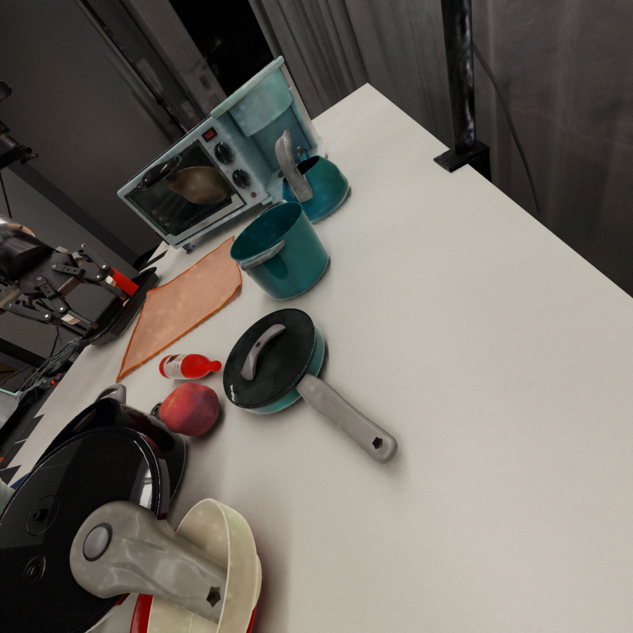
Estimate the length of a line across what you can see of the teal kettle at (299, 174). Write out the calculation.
Physical span: about 12.6 cm
Edge pixels: (275, 154), (338, 205)
Span in pixels = sqrt((338 - 275)^2 + (205 - 154)^2) = 81 px
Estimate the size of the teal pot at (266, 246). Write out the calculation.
Physical span: about 10.4 cm
Edge pixels: (254, 281), (311, 223)
Span in pixels = sqrt((311 - 254)^2 + (281 - 223)^2) = 81 px
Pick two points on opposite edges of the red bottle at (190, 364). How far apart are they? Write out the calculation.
Physical span: about 3.2 cm
Edge pixels: (190, 354), (190, 379)
Span in pixels = 379 - 354 = 25 px
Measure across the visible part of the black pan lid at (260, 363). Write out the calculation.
Physical span: about 10.9 cm
Edge pixels: (228, 396), (308, 317)
Span in pixels = sqrt((308 - 228)^2 + (396 - 317)^2) = 112 px
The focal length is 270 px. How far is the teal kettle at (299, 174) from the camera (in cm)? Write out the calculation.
Depth = focal length * physical span / span in pixels = 270 * 12.6 / 81 = 42.0 cm
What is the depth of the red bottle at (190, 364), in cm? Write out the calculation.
Depth = focal length * physical span / span in pixels = 270 * 3.2 / 25 = 34.6 cm
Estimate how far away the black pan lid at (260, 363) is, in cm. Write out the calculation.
Depth = focal length * physical span / span in pixels = 270 * 10.9 / 112 = 26.3 cm
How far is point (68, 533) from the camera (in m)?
0.176
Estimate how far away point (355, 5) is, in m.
1.137
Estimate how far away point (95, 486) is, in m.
0.190
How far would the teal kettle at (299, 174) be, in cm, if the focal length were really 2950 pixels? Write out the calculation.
Depth = focal length * physical span / span in pixels = 2950 * 12.6 / 81 = 458.9 cm
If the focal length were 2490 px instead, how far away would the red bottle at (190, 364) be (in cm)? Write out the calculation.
Depth = focal length * physical span / span in pixels = 2490 * 3.2 / 25 = 318.7 cm
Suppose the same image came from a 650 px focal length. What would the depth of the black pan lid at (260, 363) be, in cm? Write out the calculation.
Depth = focal length * physical span / span in pixels = 650 * 10.9 / 112 = 63.3 cm
